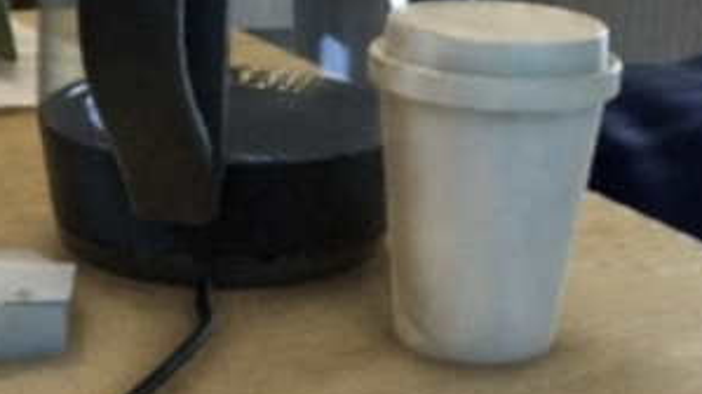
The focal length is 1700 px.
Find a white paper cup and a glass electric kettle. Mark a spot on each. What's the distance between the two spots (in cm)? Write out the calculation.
White paper cup: at (501, 280), depth ≈ 60.1 cm
Glass electric kettle: at (165, 146), depth ≈ 60.8 cm
Offset across the image ≈ 12.9 cm
Depth offset = 60.8 − 60.1 = 0.7 cm
Distance = √(offset across the image² + depth offset²) = √(12.9² + 0.7²) = 12.9 cm
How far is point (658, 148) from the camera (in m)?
1.903
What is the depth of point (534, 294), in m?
0.610
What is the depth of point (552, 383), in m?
0.606
